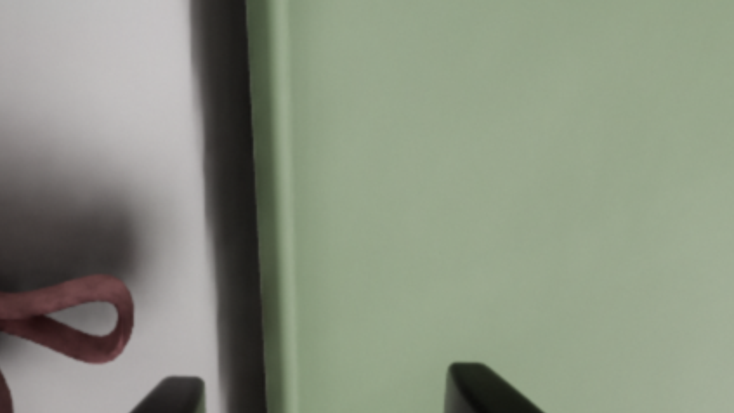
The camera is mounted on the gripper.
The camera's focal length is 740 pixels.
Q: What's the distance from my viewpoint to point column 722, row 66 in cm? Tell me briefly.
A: That's 19.7 centimeters.
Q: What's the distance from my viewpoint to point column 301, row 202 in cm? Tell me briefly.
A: That's 13.9 centimeters.
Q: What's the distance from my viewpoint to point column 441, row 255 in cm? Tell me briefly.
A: That's 16.7 centimeters.
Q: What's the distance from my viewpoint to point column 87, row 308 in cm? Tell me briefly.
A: That's 12.6 centimeters.
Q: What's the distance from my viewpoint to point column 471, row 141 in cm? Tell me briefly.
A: That's 15.8 centimeters.
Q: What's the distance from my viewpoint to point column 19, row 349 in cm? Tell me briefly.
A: That's 12.2 centimeters.
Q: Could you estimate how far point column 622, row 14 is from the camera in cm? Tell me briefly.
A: That's 16.8 centimeters.
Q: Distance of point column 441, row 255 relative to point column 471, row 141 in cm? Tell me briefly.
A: About 2.7 centimeters apart.
